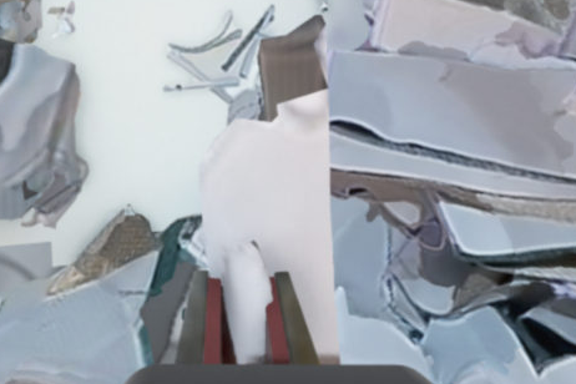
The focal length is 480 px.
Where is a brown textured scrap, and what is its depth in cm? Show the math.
Pixel: (126, 247)
Endpoints: (80, 253), (150, 225)
Apparent size = √((150 - 80)² + (253 - 225)²) = 75 px
True size ≈ 5.8 cm
Distance = focal length · true size / apparent size = 480 · 5.8 / 75 = 37.1 cm
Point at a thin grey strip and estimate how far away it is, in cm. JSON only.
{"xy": [231, 29], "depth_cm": 40.0}
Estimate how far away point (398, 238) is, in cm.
38.4
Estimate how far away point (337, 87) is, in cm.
36.6
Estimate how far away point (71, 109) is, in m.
0.342
